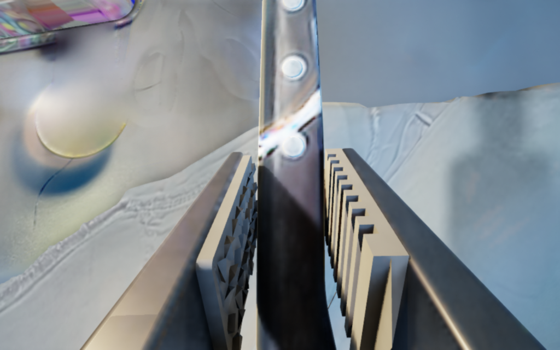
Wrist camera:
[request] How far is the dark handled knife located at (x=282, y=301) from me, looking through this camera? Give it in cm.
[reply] 6 cm.
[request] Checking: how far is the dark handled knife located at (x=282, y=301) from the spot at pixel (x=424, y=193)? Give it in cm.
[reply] Roughly 14 cm in a straight line.
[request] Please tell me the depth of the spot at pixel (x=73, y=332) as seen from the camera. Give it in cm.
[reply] Roughly 15 cm.
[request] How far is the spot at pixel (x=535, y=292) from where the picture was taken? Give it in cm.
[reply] It's roughly 14 cm from the lens.
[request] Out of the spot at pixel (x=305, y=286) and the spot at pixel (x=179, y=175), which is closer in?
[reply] The spot at pixel (x=305, y=286) is the nearer one.
